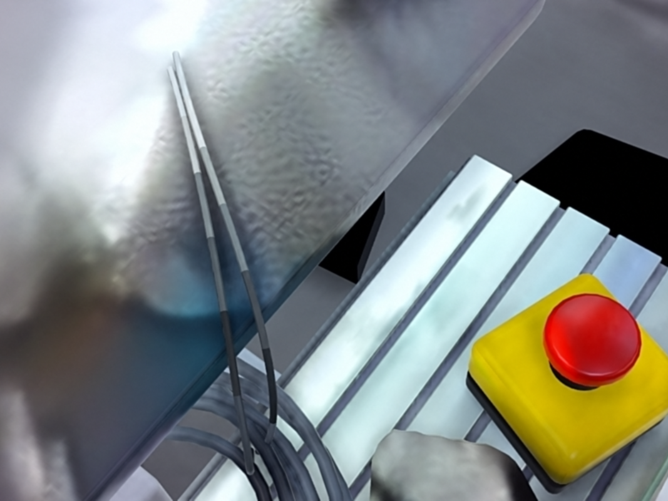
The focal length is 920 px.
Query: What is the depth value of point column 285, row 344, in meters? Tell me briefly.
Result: Roughly 1.296 m.
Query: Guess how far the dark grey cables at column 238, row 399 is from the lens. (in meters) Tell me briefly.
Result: Its depth is about 0.394 m.
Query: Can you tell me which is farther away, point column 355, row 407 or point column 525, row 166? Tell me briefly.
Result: The farther one is point column 525, row 166.
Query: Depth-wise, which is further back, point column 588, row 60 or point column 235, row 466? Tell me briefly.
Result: Point column 588, row 60 is the more distant one.
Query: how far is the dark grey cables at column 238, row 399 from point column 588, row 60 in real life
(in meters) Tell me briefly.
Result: Close to 1.282 m.
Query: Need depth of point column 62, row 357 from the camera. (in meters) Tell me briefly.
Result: Depth: 0.404 m.
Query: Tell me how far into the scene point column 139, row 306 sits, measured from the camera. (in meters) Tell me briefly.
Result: 0.415 m.
